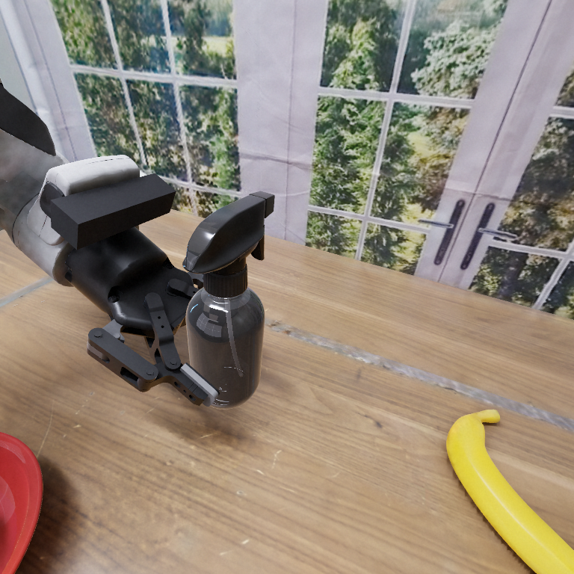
Q: Estimate the camera's range to the spray bottle at pixel column 225, row 356. In centimetres, please. Roughly is fine. Answer in a sentence.
A: It's 23 cm away.
Q: Estimate the camera's range to the yellow banana at pixel column 549, row 557. In centimetres, please. Roughly is fine. Answer in a sentence.
A: It's 23 cm away.
Q: Estimate the camera's range to the spot at column 169, row 279. In centimetres, please. Roughly is fine. Answer in a sentence.
A: It's 29 cm away.
